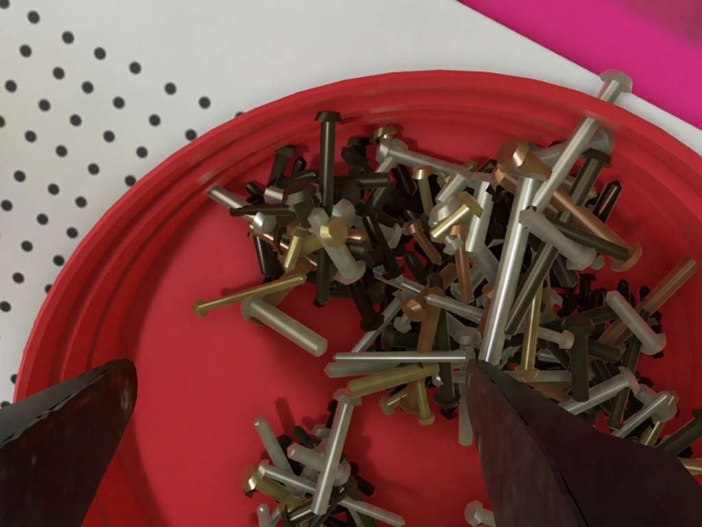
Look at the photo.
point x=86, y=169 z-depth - 117 millimetres
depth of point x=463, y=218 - 97 millimetres
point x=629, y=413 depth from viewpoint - 126 millimetres
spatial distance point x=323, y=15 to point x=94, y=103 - 44 millimetres
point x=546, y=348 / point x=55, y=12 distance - 105 millimetres
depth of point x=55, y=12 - 109 millimetres
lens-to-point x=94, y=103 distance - 114 millimetres
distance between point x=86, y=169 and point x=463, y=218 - 71 millimetres
